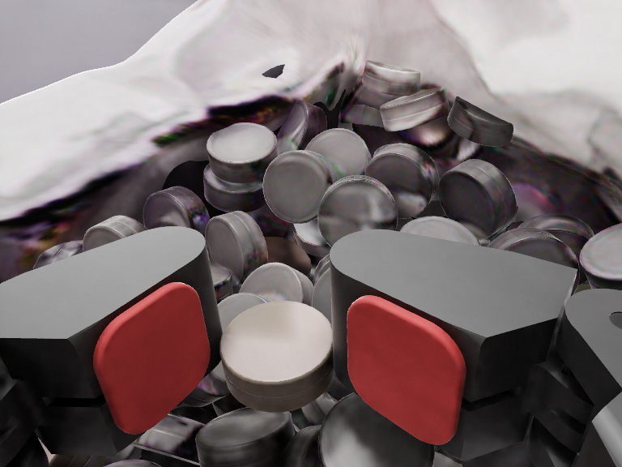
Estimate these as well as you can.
1. What's the camera depth reading for the spot at pixel (246, 355)?
128 mm
2. How far is the round cap at (262, 351) from where the picture was taken?
129 mm
3. So how far away from us is the spot at pixel (34, 141) in this picture?
185 mm
4. Let me know the depth of the spot at pixel (434, 281).
103 mm
5. In this image, which is closer: the spot at pixel (546, 68) or the spot at pixel (273, 312)?
the spot at pixel (273, 312)
